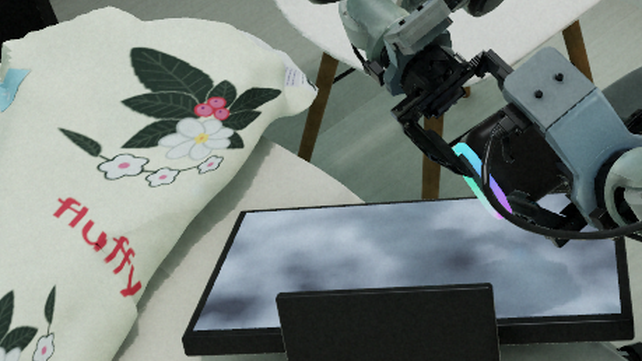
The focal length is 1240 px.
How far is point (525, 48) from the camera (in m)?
1.573
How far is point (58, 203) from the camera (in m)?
1.306
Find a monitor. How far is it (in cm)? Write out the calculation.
Position in the image: (329, 298)
Opposite edges: (187, 327), (633, 318)
Apparent span = √((633 - 187)² + (327 - 318)²) = 446 px
Physical span ≈ 39.6 cm
Depth = focal length × physical span / apparent span = 1240 × 39.6 / 446 = 110.1 cm
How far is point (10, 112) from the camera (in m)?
1.424
